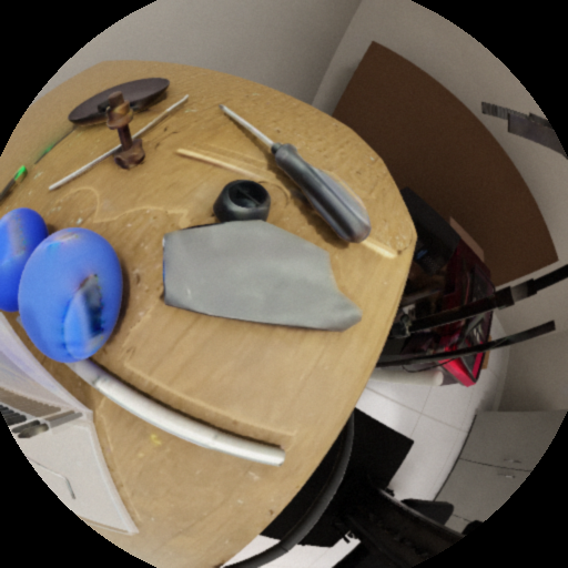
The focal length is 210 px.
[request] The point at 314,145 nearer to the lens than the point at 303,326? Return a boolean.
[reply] False
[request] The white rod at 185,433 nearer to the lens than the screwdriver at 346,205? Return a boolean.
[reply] True
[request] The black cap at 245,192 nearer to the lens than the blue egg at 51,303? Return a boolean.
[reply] False
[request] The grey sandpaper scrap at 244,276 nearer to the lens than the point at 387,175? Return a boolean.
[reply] True
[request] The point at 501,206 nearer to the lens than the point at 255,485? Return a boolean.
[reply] False
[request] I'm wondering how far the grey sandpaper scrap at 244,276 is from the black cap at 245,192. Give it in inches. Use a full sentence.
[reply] A straight line from the black cap at 245,192 to the grey sandpaper scrap at 244,276 would be 1.6 inches long.
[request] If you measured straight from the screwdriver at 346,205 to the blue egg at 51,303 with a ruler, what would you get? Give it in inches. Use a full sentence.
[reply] The estimated distance from the blue egg at 51,303 to the screwdriver at 346,205 is 4.3 inches.
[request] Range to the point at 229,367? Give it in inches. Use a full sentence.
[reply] Looking through the camera, the point at 229,367 is about 2.9 inches away.
